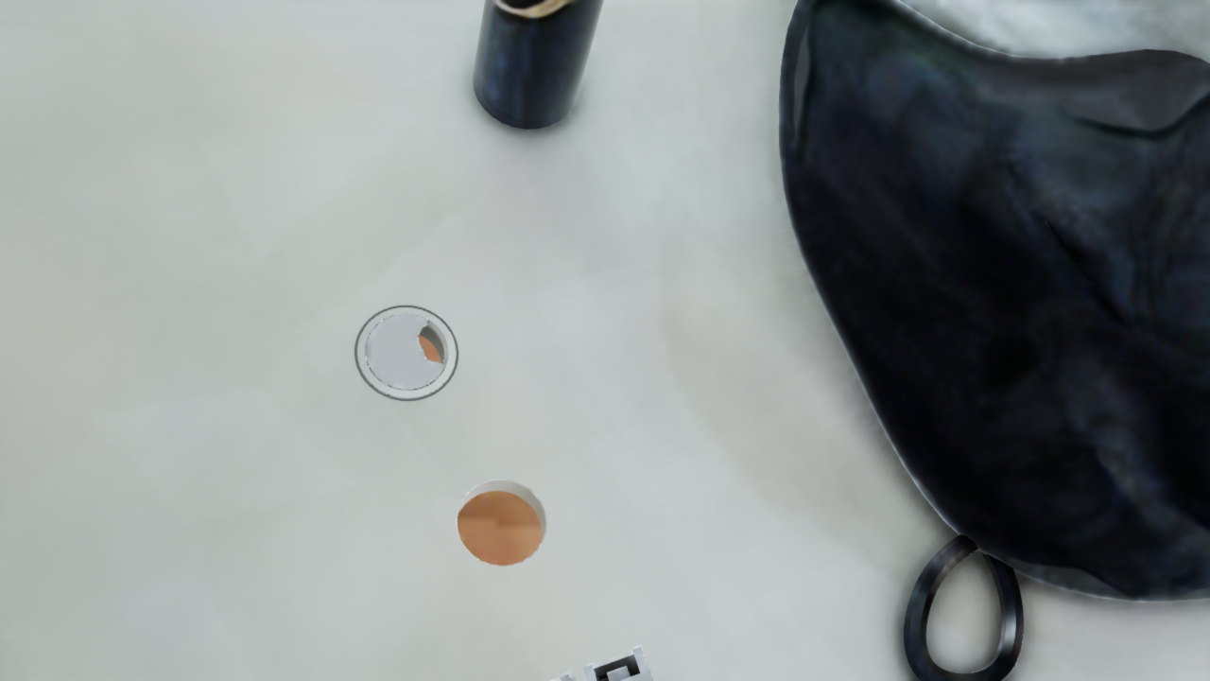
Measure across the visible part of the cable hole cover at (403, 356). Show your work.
Physical span ≈ 5.1 cm
Opposite edges: (388, 317), (416, 389)
Span in the image = √((416 − 388)² + (389 − 317)²) = 77 px
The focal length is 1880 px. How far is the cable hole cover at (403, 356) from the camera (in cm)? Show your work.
Distance from the camera = focal length × physical span ÷ span in the image = 1880 × 5.1 ÷ 77 = 124.5 cm
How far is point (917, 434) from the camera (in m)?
1.145
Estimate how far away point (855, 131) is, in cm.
113.0
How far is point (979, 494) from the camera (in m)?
1.134
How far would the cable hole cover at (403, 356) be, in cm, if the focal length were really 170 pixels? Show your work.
Distance from the camera = focal length × physical span ÷ span in the image = 170 × 5.1 ÷ 77 = 11.3 cm
